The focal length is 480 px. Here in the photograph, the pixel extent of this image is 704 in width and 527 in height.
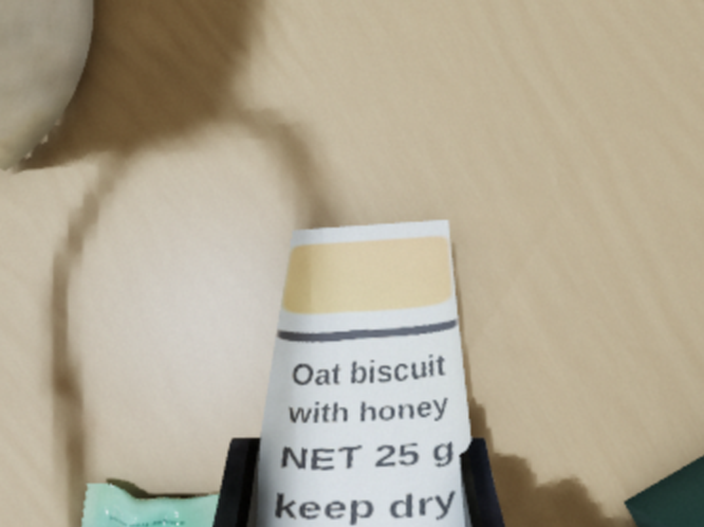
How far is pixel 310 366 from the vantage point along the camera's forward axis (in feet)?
0.38

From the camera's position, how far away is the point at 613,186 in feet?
0.61

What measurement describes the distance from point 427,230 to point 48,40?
0.14 metres

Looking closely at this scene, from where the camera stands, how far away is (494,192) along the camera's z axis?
7.32 inches

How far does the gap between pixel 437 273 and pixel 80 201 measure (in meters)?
0.14

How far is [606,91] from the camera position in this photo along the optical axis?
0.19 m

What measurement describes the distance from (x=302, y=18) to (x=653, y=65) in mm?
132

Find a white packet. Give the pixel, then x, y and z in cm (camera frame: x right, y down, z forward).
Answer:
(388,378), at (0.9, 2.9, 11.4)

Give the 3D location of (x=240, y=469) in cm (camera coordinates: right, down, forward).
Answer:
(-2.5, 4.7, 10.0)

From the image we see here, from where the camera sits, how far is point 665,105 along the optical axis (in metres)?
0.19

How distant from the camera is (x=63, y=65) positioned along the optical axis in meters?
0.18

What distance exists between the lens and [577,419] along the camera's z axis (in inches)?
6.84

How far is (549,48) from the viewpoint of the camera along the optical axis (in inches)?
7.66

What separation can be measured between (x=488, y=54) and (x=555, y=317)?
10.1 cm

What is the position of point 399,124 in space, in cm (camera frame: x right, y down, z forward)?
(1.8, -4.8, 18.9)
